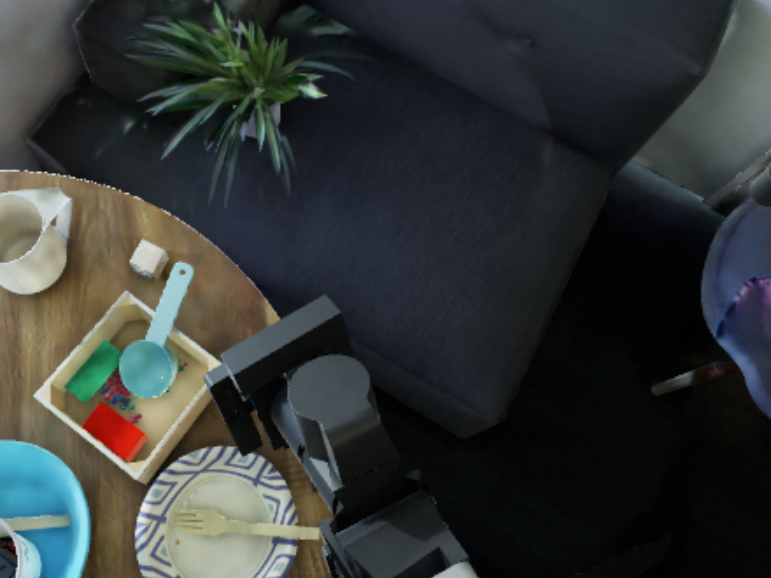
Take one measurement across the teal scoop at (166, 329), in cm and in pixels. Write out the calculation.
True size ≈ 14.0 cm
Edge pixels: (134, 393), (194, 274)
Apparent size = sqrt((194 - 134)^2 + (393 - 274)^2) = 133 px
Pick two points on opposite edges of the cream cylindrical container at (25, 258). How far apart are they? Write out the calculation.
True size ≈ 11.3 cm
Edge pixels: (18, 190), (18, 292)
Apparent size = 292 - 190 = 102 px
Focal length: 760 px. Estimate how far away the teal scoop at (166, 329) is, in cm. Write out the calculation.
Depth = focal length * true size / apparent size = 760 * 14.0 / 133 = 80.0 cm
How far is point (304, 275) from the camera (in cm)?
157.6
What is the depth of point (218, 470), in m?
0.757
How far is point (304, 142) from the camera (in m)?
1.695
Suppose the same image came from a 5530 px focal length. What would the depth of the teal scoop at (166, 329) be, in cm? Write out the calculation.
Depth = focal length * true size / apparent size = 5530 * 14.0 / 133 = 582.1 cm
